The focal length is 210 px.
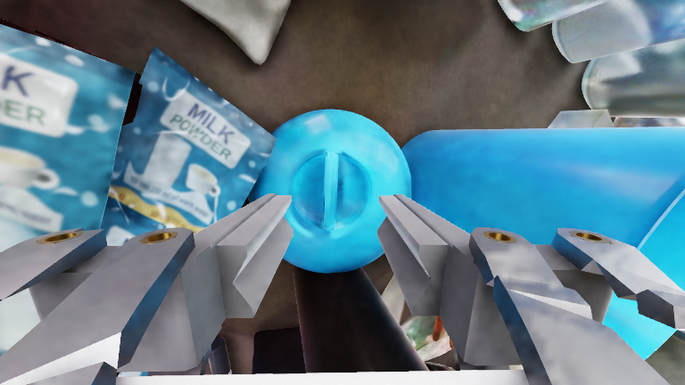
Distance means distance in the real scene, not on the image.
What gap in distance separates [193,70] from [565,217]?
23.6 centimetres

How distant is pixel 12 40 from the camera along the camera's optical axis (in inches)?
3.41

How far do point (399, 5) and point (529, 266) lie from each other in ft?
0.762

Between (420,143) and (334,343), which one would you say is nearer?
(334,343)

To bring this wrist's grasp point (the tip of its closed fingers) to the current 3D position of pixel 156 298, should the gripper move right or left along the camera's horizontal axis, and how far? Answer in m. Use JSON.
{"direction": "left", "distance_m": 0.023}

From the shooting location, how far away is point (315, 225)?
15.9 cm

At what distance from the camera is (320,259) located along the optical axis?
0.166 metres

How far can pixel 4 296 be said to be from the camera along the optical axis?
29 millimetres

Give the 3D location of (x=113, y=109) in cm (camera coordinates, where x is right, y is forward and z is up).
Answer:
(-11.0, 10.1, 4.0)

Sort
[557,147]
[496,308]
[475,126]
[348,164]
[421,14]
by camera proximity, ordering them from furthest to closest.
1. [475,126]
2. [421,14]
3. [348,164]
4. [557,147]
5. [496,308]

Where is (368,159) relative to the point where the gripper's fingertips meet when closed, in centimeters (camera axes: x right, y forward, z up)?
(2.4, 5.1, 3.7)

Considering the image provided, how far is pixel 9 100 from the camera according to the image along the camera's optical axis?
3.29 inches

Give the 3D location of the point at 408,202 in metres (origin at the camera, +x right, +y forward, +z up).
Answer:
(0.028, 0.090, -0.004)

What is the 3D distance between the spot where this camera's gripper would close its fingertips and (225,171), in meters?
0.089

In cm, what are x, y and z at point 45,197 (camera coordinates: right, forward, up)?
(-12.6, 8.9, -0.2)

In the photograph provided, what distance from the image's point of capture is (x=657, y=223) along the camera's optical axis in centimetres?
6.7

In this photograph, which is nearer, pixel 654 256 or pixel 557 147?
pixel 557 147

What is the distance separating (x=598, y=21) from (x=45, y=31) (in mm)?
444

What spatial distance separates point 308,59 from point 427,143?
0.417 ft

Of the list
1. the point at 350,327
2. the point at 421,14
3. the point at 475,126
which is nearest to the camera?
the point at 350,327

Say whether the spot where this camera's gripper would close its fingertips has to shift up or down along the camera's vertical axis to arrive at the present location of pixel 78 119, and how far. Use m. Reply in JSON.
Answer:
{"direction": "up", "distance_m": 0.044}

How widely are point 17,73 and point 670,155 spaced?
0.825 ft

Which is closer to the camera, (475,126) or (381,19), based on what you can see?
(381,19)

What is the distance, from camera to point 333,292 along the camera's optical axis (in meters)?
0.158

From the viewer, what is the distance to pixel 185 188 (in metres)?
0.134

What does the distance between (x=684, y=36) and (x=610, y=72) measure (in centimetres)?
6.9

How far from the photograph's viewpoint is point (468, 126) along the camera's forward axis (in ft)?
0.811
